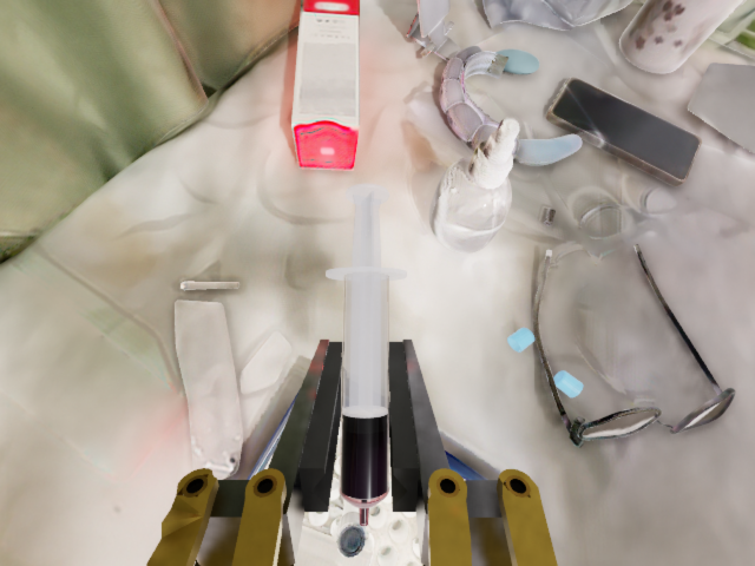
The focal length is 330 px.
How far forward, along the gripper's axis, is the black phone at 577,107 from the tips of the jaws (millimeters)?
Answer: Approx. 284 millimeters
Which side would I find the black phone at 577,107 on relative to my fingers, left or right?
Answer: Right
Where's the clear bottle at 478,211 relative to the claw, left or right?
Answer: Right
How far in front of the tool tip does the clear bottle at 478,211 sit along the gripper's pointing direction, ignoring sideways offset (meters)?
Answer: Approx. 0.119 meters
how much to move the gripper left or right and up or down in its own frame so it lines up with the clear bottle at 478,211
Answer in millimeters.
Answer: 83 millimeters right, 50 millimeters up
